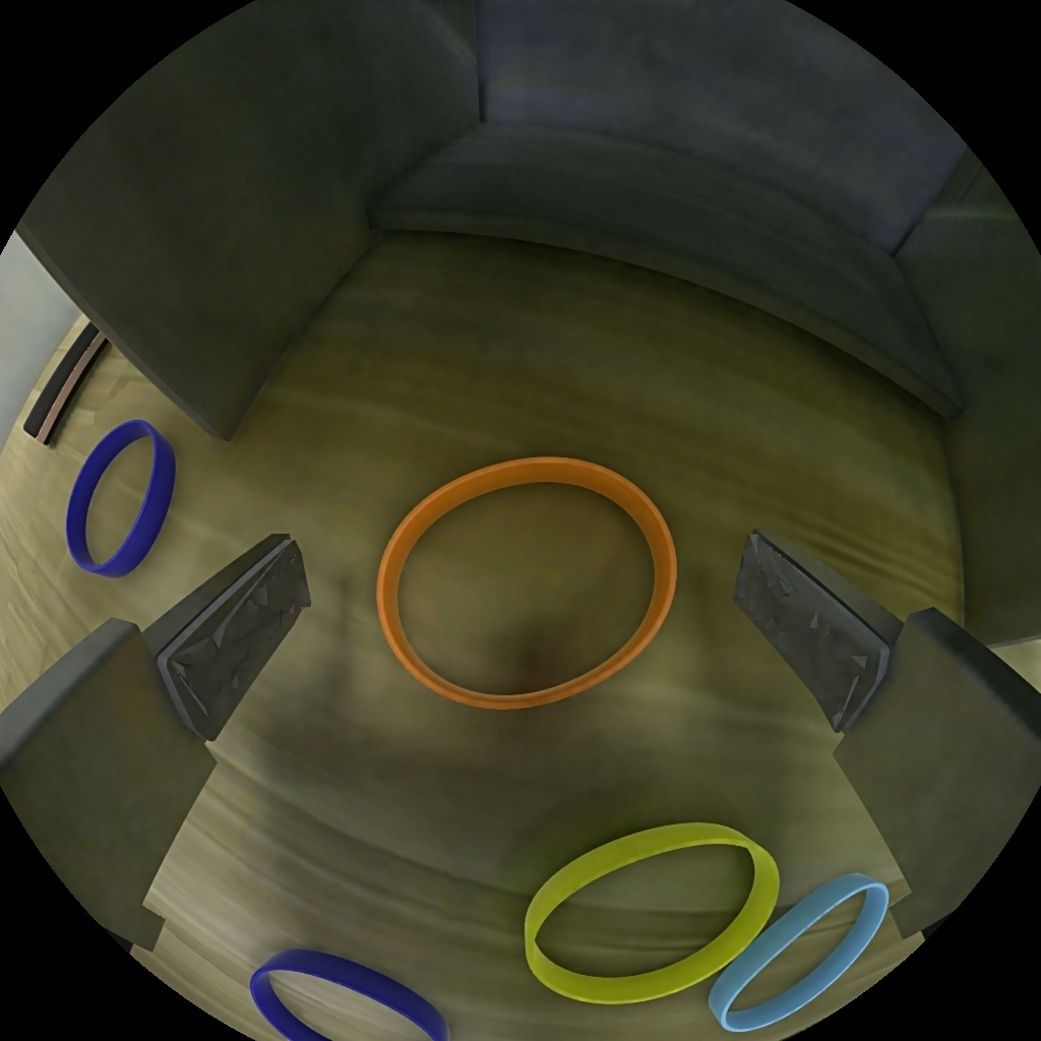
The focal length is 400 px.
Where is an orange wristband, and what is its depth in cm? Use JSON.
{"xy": [386, 612], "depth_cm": 8.6}
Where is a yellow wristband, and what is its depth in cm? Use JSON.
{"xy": [596, 868], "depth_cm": 6.7}
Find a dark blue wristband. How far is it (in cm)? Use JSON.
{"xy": [144, 522], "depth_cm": 9.4}
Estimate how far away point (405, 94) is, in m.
0.104
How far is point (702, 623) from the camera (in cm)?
9.6
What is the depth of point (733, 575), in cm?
10.1
